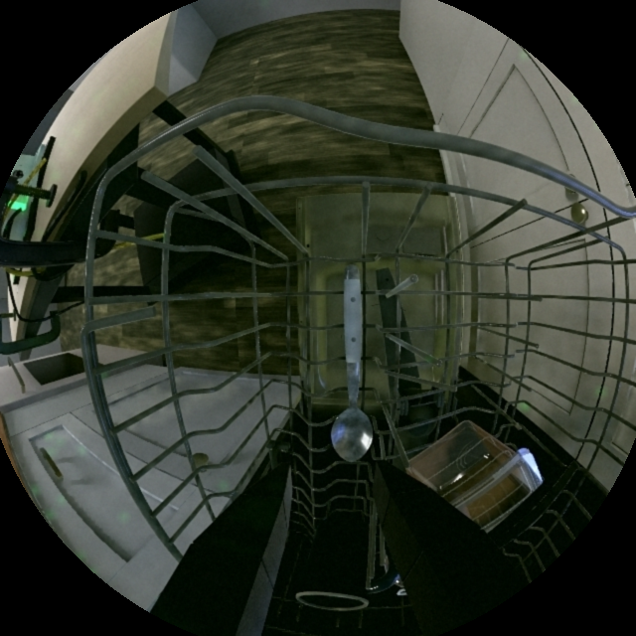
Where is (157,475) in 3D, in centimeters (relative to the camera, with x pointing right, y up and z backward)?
(-26.0, -25.6, -25.5)

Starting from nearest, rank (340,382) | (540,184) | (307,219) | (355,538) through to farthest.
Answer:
(355,538), (540,184), (307,219), (340,382)

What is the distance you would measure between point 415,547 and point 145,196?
53.7 cm

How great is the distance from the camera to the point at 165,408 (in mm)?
509

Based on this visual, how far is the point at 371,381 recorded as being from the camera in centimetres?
57.0

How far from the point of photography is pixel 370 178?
0.311 feet

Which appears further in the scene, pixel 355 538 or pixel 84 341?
pixel 355 538

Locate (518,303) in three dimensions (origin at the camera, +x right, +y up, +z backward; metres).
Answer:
(0.466, 0.034, -0.404)

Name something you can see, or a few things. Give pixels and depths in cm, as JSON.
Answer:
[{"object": "spoon", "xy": [354, 446], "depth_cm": 21.2}]

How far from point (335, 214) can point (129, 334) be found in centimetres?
130.2

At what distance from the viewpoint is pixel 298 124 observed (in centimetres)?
78.0

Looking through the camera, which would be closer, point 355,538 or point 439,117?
point 355,538

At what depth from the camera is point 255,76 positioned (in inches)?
30.61

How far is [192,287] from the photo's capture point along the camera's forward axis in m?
0.934

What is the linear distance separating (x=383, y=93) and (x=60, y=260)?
125.7 cm

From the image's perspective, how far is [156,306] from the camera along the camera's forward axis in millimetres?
987

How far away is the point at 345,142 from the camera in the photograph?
758 mm
